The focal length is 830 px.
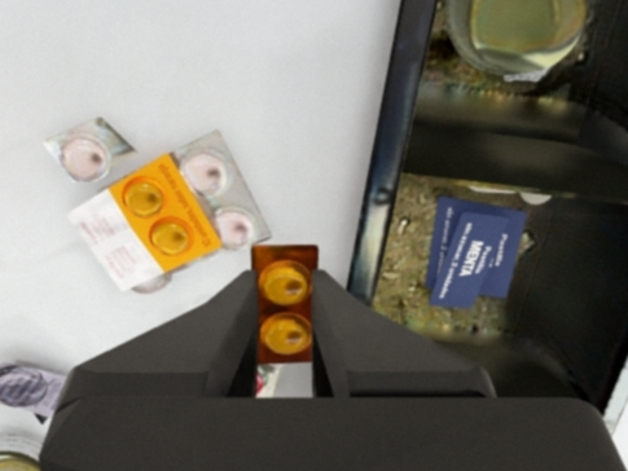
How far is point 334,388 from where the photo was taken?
4.96 inches

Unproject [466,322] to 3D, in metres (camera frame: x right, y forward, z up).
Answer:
(0.046, 0.252, -0.027)

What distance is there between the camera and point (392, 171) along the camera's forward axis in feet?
0.632

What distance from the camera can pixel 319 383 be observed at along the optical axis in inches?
6.60

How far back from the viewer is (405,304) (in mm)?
249

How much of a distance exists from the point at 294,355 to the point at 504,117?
0.085 meters

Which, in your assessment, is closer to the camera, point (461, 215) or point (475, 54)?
point (475, 54)

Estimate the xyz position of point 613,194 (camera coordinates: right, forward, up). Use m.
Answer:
(0.072, 0.200, 0.010)

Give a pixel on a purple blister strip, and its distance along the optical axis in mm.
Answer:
(27,381), 251 mm

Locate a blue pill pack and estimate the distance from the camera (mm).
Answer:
(471,271), 238 mm

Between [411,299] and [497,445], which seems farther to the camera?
[411,299]

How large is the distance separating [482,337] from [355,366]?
15.2 cm

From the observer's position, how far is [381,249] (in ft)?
0.665

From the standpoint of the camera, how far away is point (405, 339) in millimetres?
125

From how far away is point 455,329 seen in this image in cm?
25.4

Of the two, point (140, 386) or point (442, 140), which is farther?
point (442, 140)

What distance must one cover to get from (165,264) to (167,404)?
0.450ft

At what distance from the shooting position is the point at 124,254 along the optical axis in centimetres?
23.5

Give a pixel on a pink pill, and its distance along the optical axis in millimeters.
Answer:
(93, 157), 221 millimeters

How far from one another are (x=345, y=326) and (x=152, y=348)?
0.103ft
